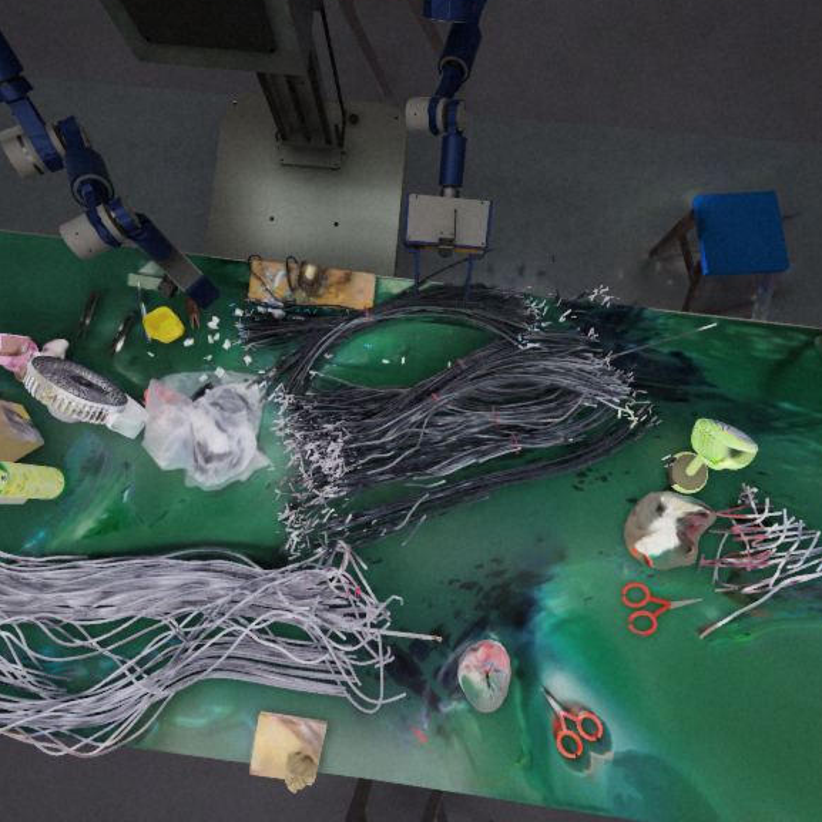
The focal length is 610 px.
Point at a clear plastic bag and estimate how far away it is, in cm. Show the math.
Position in the image: (211, 422)
Opposite edges: (205, 371), (205, 491)
Size in the image = 491 - 371 = 120 px
Actual size ≈ 24.2 cm
Depth = focal length × actual size / size in the image = 610 × 24.2 / 120 = 123.0 cm
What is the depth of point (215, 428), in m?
1.205
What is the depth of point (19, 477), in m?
1.082
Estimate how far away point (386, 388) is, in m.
1.209
